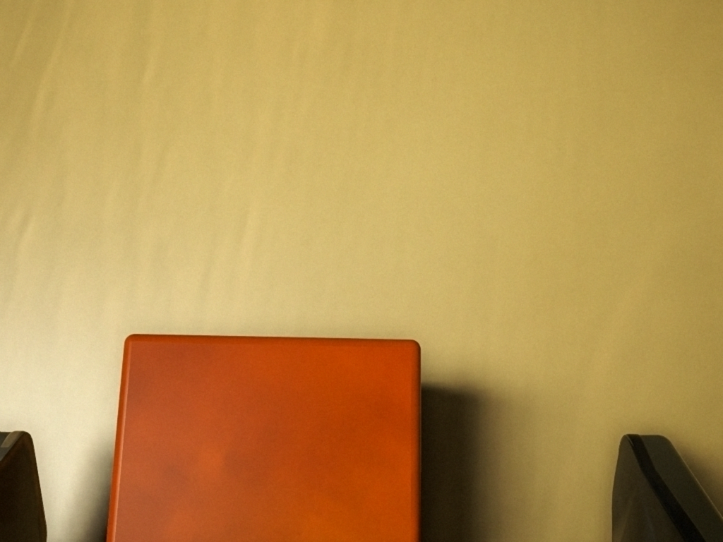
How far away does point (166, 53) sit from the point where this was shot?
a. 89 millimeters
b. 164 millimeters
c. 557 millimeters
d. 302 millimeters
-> b
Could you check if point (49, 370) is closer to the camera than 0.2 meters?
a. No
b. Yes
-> b
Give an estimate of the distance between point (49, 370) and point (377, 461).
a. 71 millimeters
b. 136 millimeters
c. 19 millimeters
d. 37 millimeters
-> a
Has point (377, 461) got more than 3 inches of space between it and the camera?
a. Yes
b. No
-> a
